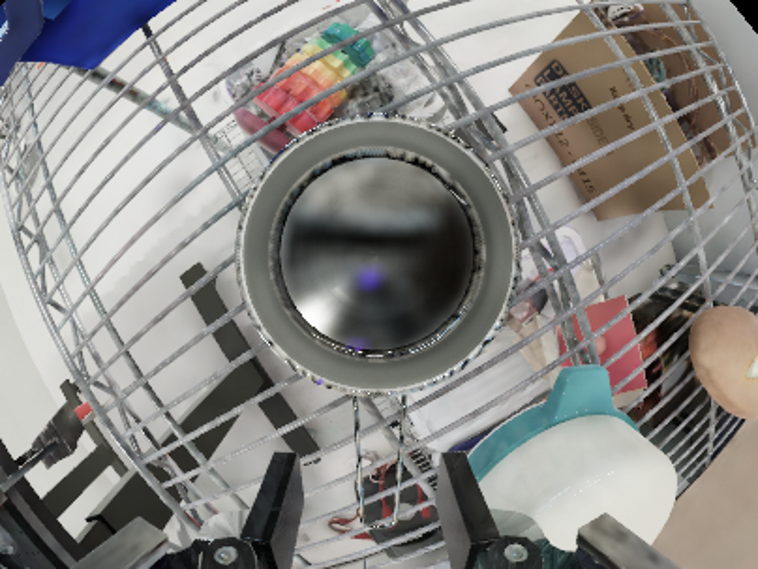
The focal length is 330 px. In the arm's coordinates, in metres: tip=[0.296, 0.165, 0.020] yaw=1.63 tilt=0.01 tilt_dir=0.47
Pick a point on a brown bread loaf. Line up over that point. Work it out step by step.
Brown bread loaf: at (725, 337)
Where the gripper would land: (368, 400)
Gap right in the picture ≈ 0.195 m
Gap up in the picture ≈ 0.037 m
Picture right, in the arm's axes = (cos(yaw), sin(yaw)) = (cos(1.63), sin(1.63)) = (-0.059, 0.998)
Picture up, in the arm's axes = (-sin(yaw), cos(yaw)) = (-0.998, -0.059)
Move = gap right · picture right + gap up · picture up = 0.195 · (-0.059, 0.998) + 0.037 · (-0.998, -0.059) = (-0.048, 0.192) m
New position = tip + move = (0.296, 0.165) + (-0.048, 0.192) = (0.248, 0.357) m
Distance to move = √((-0.048)² + 0.192²) = 0.198 m
Lined up before the move (within 0.02 m)? 0.198 ≥ 0.02, so no
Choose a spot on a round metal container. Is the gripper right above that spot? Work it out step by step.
Round metal container: at (381, 203)
Where the gripper would land: (368, 400)
Gap right in the picture ≈ 0.006 m
Gap up in the picture ≈ 0.087 m
Picture right, in the arm's axes = (cos(yaw), sin(yaw)) = (cos(1.63), sin(1.63)) = (-0.059, 0.998)
Picture up, in the arm's axes = (-sin(yaw), cos(yaw)) = (-0.998, -0.059)
Move = gap right · picture right + gap up · picture up = 0.006 · (-0.059, 0.998) + 0.087 · (-0.998, -0.059) = (-0.087, 0.001) m
New position = tip + move = (0.296, 0.165) + (-0.087, 0.001) = (0.209, 0.166) m
Distance to move = √((-0.087)² + 0.001²) = 0.087 m
Lined up (within 0.02 m)? 0.087 ≥ 0.02, so no
